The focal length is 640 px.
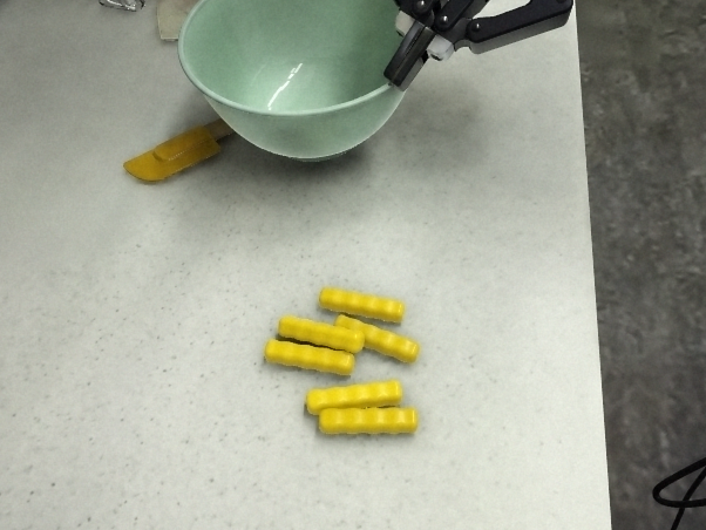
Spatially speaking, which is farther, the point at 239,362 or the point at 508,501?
the point at 239,362

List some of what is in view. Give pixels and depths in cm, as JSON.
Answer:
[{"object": "spatula", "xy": [153, 162], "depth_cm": 48.6}, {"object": "green bowl", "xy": [248, 41], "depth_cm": 47.8}]

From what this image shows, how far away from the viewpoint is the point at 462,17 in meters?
0.366

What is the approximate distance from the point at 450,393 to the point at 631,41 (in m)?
2.067

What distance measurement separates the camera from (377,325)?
391mm

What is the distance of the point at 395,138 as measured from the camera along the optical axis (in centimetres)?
49.7

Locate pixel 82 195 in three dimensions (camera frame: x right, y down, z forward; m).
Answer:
(-0.204, -0.053, 0.474)

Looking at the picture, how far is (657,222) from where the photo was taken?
1.590m

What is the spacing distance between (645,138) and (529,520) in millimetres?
1699

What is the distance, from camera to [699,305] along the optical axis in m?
1.434

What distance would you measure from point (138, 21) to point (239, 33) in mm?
212

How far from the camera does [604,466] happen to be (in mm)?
332

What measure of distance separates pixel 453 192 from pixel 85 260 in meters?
0.262

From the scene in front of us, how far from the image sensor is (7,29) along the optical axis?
0.628 meters

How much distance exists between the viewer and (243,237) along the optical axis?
1.445ft

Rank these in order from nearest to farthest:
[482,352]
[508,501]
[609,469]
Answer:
[508,501] < [482,352] < [609,469]

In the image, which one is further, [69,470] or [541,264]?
[541,264]

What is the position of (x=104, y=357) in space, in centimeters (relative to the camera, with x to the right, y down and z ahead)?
(-15.1, 5.6, 38.5)
